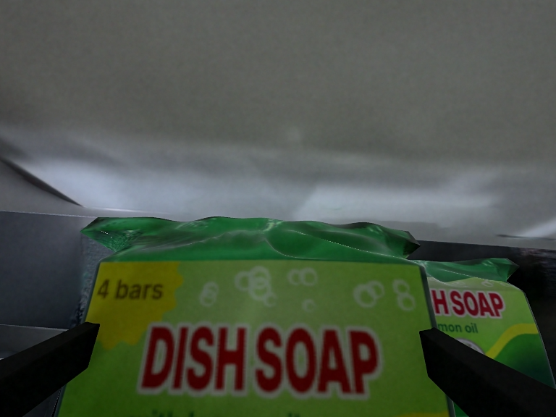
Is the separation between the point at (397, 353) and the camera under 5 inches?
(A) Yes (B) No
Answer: A
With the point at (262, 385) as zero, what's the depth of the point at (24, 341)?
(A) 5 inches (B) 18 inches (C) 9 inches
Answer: A
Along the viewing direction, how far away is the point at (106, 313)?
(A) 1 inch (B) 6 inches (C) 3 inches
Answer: C
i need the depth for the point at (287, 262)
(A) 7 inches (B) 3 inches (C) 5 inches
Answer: B
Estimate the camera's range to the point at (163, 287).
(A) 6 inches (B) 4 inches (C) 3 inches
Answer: C
